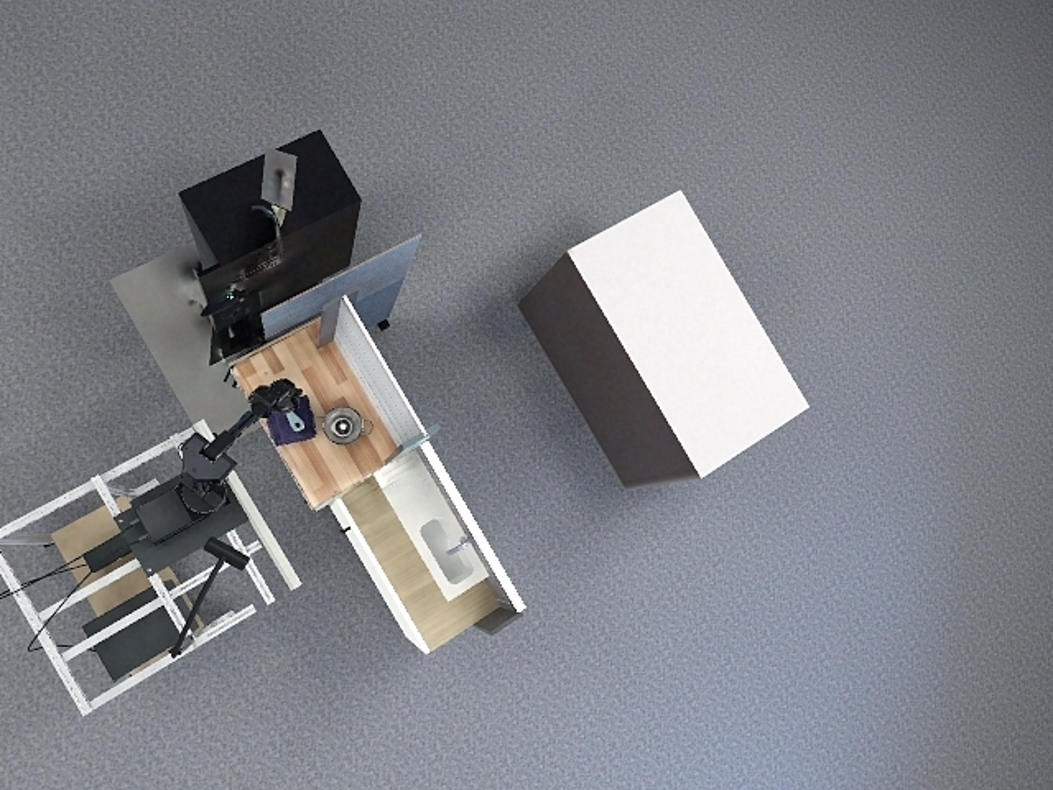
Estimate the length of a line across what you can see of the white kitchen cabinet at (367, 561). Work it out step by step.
Actual size ≈ 45.5 cm
Edge pixels: (334, 503), (418, 648)
Apparent size = √((418 - 334)² + (648 - 503)²) = 168 px
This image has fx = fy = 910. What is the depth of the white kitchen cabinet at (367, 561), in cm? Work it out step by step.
Distance = focal length × actual size / apparent size = 910 × 45.5 / 168 = 246.5 cm
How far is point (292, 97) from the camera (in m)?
2.975
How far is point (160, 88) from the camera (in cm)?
287.7
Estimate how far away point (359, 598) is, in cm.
278.0
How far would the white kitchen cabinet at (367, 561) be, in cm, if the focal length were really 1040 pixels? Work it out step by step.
Distance = focal length × actual size / apparent size = 1040 × 45.5 / 168 = 281.7 cm
